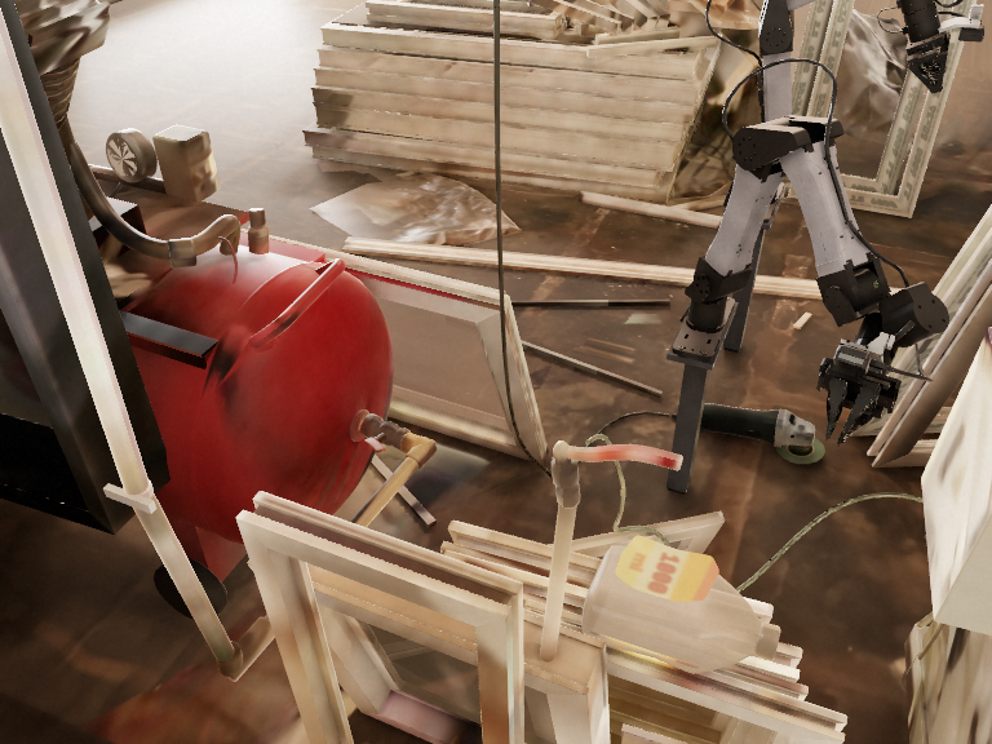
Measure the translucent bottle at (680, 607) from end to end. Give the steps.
True size ≈ 18.1 cm
Opposite edges: (594, 578), (763, 635)
Apparent size = √((763 - 594)² + (635 - 578)²) = 178 px
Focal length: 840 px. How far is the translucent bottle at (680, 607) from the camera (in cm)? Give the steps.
Distance from the camera = focal length · true size / apparent size = 840 · 18.1 / 178 = 85.4 cm
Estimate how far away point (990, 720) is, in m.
1.019
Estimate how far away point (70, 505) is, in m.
1.168
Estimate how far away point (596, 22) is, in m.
2.697
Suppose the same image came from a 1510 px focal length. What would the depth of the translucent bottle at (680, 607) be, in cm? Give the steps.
Distance from the camera = focal length · true size / apparent size = 1510 · 18.1 / 178 = 153.5 cm
